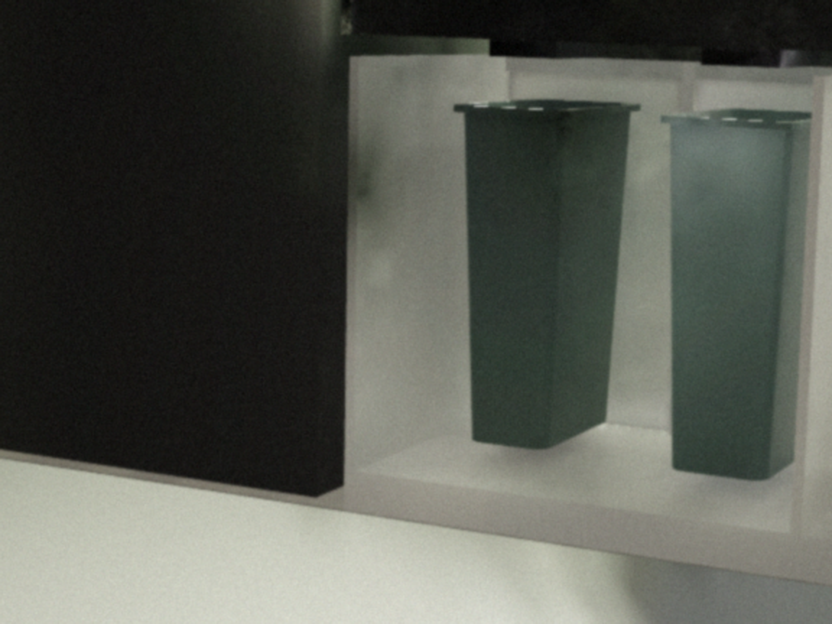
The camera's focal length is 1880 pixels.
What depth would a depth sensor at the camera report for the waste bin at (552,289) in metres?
3.29 m

